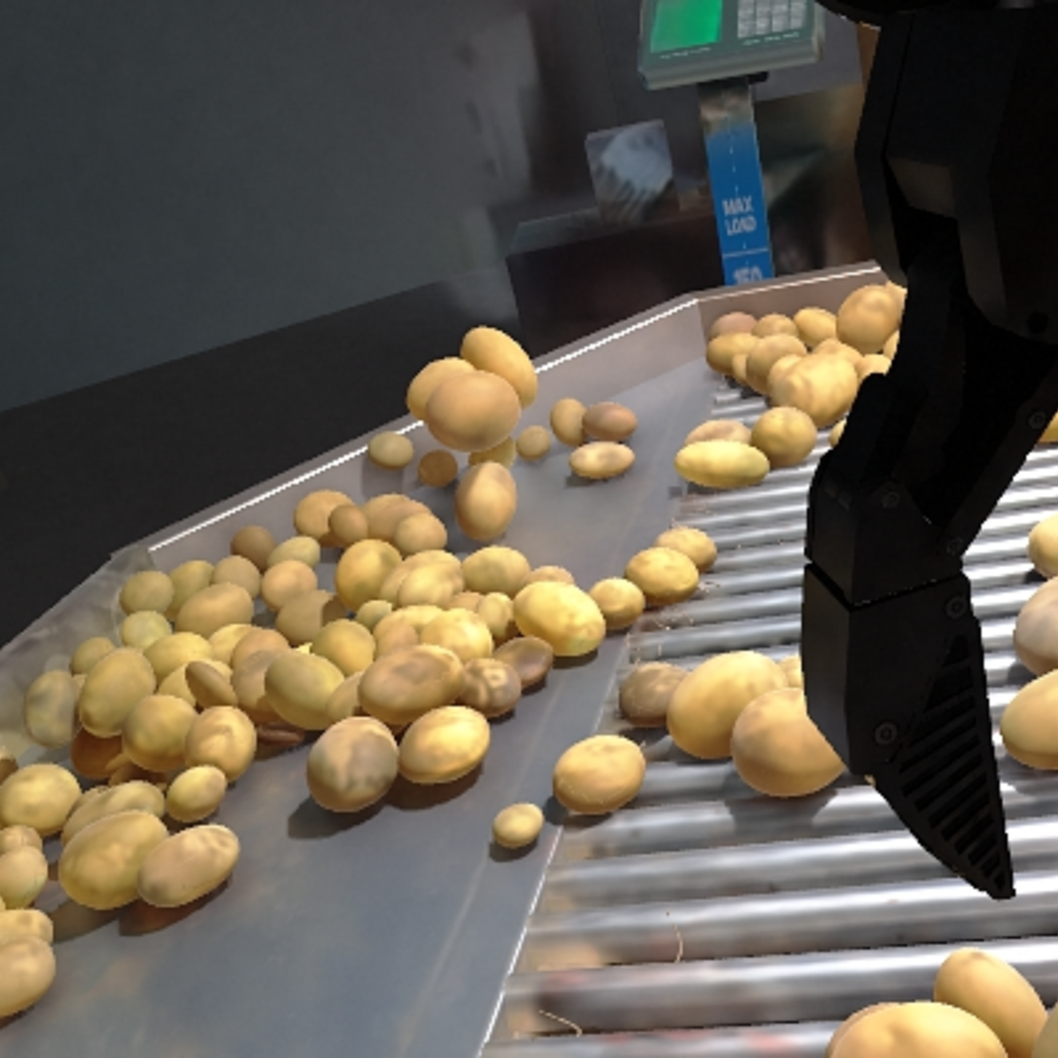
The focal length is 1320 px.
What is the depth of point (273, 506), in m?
0.985
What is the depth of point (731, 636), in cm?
66.7
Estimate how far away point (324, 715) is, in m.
0.664
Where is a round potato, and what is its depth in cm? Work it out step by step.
Position in the image: (609, 784)
Edges: (552, 774), (645, 774)
Size in pixels = 645 - 552 = 93 px
True size: about 3.8 cm
Depth = focal length * true size / size in pixels = 1320 * 3.8 / 93 = 53.9 cm
